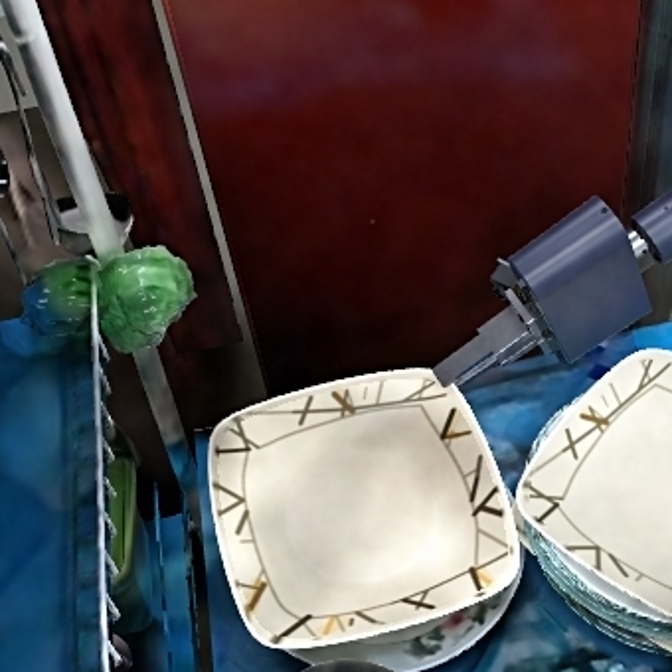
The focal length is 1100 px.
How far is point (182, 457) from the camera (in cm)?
102.6
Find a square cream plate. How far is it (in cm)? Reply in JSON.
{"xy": [348, 538], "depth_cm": 84.4}
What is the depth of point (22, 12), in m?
0.674
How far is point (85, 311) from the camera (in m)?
0.804
